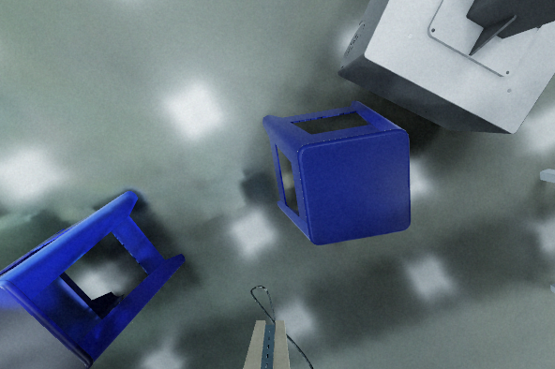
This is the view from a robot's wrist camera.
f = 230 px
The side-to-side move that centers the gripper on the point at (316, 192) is 7.5 cm to the right.
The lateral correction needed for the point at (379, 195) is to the right.
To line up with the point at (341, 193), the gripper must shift right.
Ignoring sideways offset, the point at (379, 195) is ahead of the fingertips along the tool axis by 39.4 cm.
